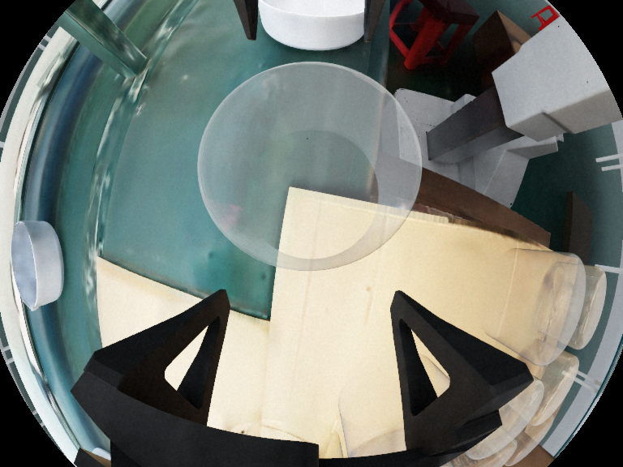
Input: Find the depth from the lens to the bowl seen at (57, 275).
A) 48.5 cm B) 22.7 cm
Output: B
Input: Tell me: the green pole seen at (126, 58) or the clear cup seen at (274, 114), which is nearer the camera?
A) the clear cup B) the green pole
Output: A
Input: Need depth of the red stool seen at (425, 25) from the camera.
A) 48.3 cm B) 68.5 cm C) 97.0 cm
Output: B
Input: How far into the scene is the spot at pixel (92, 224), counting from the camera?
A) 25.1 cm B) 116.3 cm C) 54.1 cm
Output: A
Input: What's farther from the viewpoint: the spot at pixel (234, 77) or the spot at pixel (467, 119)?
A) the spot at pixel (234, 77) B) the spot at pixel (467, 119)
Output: B
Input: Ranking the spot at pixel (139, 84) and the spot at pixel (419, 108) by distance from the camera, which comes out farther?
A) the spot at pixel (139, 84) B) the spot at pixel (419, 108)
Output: B
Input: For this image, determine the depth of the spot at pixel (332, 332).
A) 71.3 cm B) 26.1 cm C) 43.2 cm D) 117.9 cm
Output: B
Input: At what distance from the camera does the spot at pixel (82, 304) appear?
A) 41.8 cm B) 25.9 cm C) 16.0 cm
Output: B
